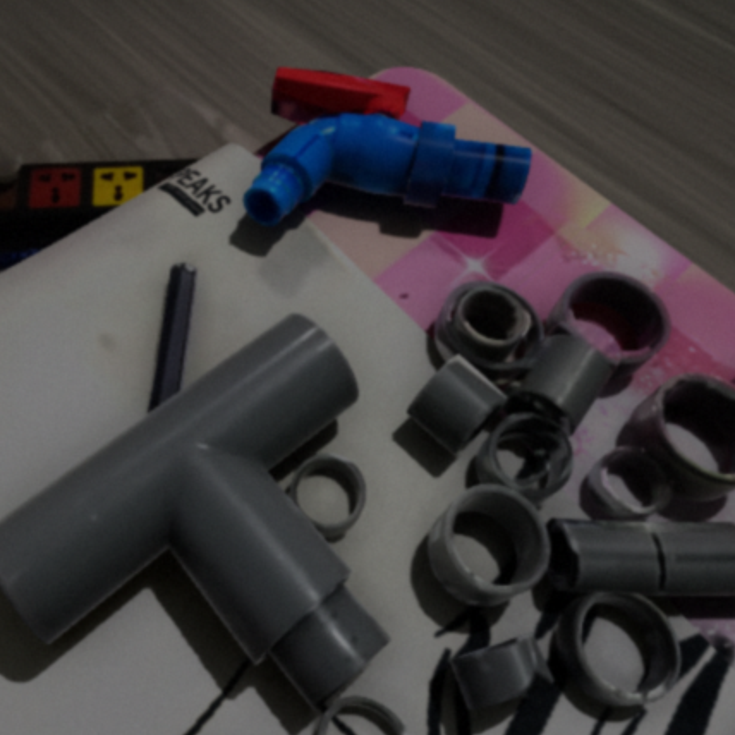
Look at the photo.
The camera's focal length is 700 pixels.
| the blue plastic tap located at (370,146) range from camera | 25.5 cm |
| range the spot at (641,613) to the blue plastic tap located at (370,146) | 17.1 cm |
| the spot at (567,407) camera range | 22.1 cm |
